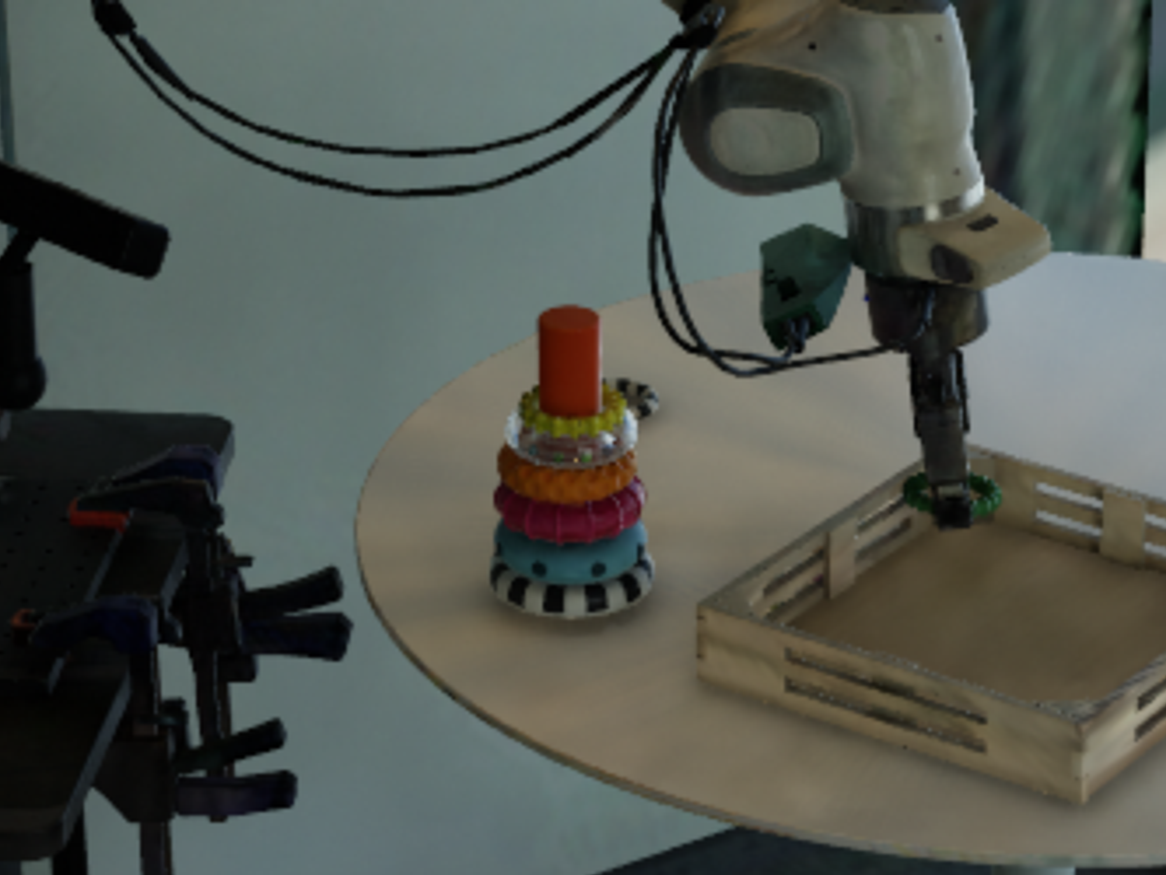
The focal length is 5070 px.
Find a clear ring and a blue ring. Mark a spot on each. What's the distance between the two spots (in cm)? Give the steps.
Clear ring: pixel (572, 456), depth: about 319.7 cm
Blue ring: pixel (565, 558), depth: about 322.2 cm
Difference across the image: about 6.4 cm
Depth difference = 322.2 - 319.7 = 2.5 cm
Distance = sqrt(difference across the image^2 + depth difference^2) = sqrt(6.4^2 + 2.5^2) = 6.9 cm
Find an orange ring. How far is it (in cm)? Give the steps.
Location: (547, 481)
Opposite edges: (497, 470), (633, 478)
Span in the image = sqrt((633 - 497)^2 + (478 - 470)^2) = 136 px
Real span: about 8.6 cm
Distance from the camera = focal length * real span / span in the image = 5070 * 8.6 / 136 = 320.6 cm
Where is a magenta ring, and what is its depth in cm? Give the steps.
Location: (618, 516)
Opposite edges: (497, 513), (640, 509)
Span in the image = sqrt((640 - 497)^2 + (513 - 509)^2) = 143 px
Real span: about 9.1 cm
Distance from the camera = focal length * real span / span in the image = 5070 * 9.1 / 143 = 322.6 cm
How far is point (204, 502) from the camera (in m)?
3.435
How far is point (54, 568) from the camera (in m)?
3.381
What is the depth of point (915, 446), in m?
3.505
